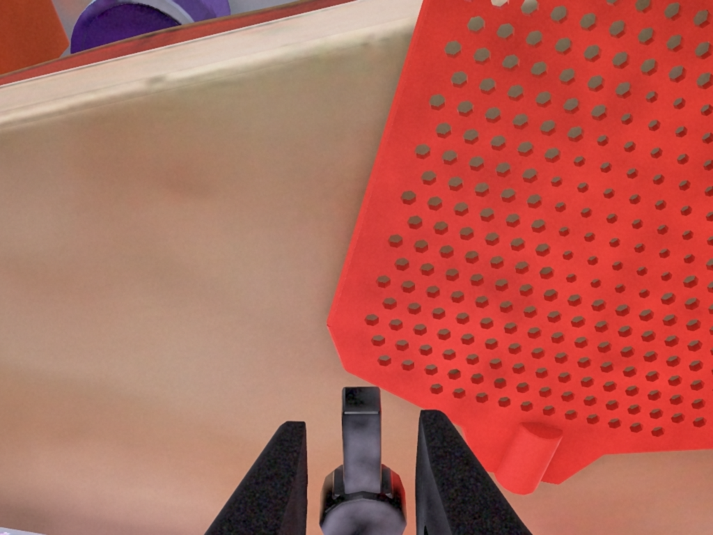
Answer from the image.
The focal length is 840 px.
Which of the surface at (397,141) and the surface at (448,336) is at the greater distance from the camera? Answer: The surface at (448,336).
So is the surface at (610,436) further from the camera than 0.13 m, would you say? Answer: Yes.
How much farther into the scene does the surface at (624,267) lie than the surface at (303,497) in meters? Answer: Roughly 0.106 m.
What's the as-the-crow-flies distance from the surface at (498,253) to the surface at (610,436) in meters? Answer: Roughly 0.074 m.
